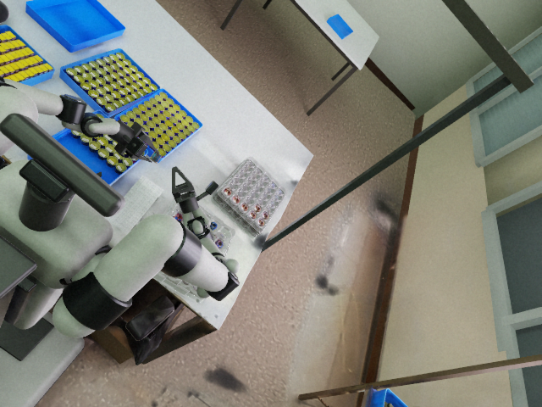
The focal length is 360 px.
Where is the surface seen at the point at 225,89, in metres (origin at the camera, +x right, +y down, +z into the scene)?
(-0.235, -0.591, 1.870)

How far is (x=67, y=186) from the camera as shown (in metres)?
0.466

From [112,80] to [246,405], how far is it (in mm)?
1677

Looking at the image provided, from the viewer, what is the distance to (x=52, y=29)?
134.0 cm

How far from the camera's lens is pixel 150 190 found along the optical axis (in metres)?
1.242

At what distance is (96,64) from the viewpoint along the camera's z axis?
139.2cm

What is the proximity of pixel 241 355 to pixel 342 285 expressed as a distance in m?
1.065

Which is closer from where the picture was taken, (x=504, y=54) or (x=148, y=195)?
(x=504, y=54)

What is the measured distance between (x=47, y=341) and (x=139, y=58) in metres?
1.204

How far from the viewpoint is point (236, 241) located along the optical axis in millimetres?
1426

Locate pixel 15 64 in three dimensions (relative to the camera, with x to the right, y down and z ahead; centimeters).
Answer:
(-83.1, -45.1, 117.2)

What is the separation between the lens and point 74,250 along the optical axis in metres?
0.560

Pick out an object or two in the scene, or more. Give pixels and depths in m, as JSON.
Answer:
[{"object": "blue tray", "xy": [182, 108], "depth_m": 1.559}]

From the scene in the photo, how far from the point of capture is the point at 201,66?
1.837 metres

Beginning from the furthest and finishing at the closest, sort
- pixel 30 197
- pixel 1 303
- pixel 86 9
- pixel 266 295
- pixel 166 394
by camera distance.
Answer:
pixel 266 295 → pixel 166 394 → pixel 86 9 → pixel 1 303 → pixel 30 197

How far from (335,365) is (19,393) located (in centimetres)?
175.3

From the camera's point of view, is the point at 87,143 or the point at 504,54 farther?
the point at 87,143

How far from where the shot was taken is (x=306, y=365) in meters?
2.224
